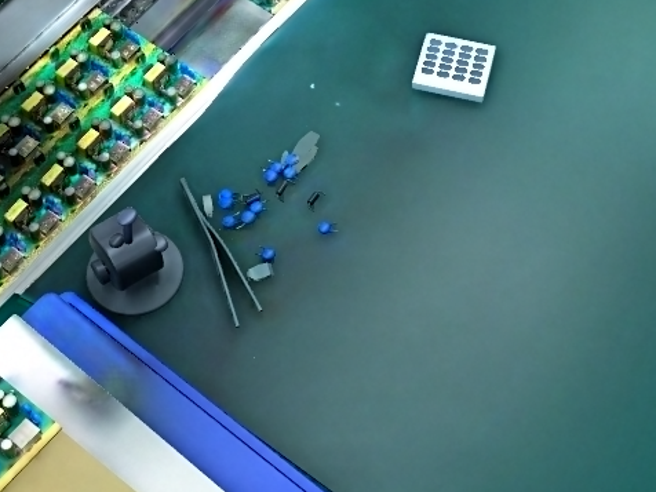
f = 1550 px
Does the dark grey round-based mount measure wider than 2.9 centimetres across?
yes
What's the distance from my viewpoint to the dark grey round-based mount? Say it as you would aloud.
eighty-five centimetres
